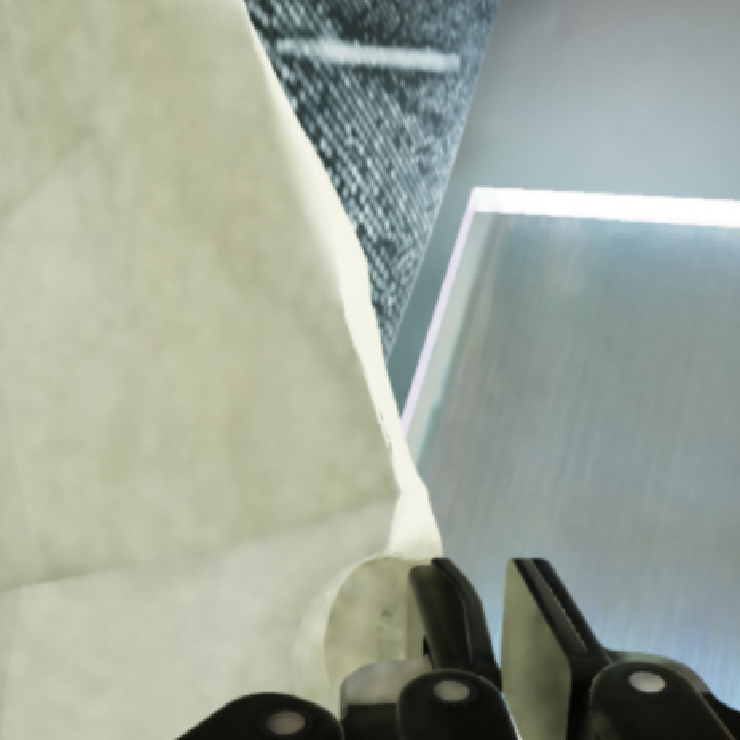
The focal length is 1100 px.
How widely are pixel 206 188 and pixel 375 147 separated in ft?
3.779

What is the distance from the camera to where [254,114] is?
195 mm

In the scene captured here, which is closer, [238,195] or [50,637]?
[238,195]

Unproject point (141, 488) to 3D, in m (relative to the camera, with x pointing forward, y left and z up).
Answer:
(0.258, 0.053, -0.028)

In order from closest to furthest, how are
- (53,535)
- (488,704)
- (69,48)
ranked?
(488,704) → (69,48) → (53,535)

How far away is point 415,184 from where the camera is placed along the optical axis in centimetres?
146.0

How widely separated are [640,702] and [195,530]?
0.458ft

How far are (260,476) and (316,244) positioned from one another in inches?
2.16

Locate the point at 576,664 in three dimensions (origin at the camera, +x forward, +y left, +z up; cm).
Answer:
(13.1, -2.5, -3.5)

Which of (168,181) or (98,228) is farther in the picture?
(98,228)

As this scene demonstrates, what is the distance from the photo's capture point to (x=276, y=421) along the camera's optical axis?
214mm

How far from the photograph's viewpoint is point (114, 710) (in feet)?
0.811

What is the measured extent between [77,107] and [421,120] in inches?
48.65

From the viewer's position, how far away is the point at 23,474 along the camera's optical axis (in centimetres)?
29.1

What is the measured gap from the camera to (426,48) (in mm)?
1439

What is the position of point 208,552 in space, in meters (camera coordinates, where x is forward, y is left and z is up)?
(0.242, 0.036, -0.040)

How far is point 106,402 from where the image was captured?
26.4 cm

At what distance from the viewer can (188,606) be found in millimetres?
242

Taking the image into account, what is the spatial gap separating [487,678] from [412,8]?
1.346m

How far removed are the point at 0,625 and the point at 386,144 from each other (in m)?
1.135

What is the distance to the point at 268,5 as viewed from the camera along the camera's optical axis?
1103mm

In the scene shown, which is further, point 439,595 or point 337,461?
point 337,461

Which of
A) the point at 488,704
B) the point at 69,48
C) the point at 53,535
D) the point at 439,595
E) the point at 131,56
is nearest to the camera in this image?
the point at 488,704
